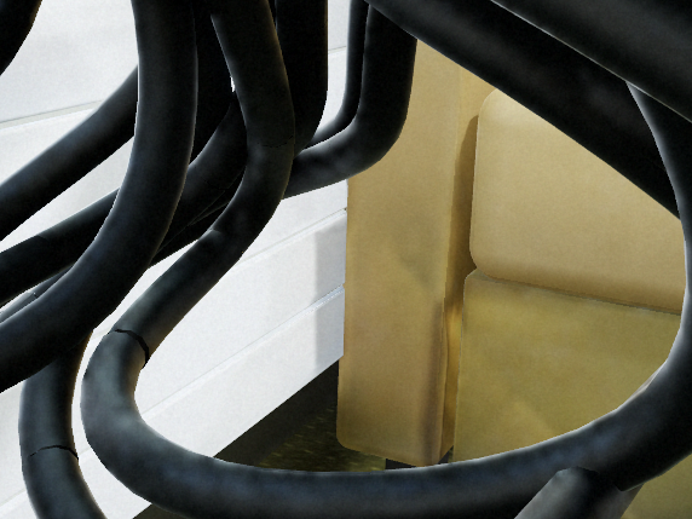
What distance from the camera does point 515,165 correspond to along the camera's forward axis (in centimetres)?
90.8

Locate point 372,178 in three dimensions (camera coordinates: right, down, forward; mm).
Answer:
(23, -72, 981)

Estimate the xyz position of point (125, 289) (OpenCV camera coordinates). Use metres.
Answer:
(-0.029, 0.004, 0.145)

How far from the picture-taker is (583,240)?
0.900 meters

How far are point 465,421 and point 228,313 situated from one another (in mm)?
287

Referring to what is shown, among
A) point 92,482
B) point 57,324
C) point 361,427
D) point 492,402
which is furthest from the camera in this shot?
point 361,427

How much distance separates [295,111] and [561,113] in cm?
7.7

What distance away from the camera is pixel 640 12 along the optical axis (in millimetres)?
74

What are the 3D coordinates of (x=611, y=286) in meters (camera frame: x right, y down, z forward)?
(0.218, 0.022, 0.903)

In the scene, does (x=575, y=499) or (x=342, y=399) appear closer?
(x=575, y=499)

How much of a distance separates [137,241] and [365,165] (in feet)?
0.188

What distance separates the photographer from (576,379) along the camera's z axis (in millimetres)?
953

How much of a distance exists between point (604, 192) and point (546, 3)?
0.829 m

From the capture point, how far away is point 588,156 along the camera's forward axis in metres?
0.880

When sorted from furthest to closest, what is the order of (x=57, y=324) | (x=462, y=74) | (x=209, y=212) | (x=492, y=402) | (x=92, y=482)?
(x=492, y=402), (x=462, y=74), (x=92, y=482), (x=209, y=212), (x=57, y=324)

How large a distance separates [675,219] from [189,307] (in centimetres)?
73.0

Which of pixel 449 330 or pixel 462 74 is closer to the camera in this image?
pixel 462 74

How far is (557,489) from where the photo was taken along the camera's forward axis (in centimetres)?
10.9

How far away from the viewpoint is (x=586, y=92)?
0.112 meters

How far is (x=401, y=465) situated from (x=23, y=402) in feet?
3.073

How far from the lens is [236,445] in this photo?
3.710ft

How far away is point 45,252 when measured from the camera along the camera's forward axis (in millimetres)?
194

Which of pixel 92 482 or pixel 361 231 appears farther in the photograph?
pixel 361 231
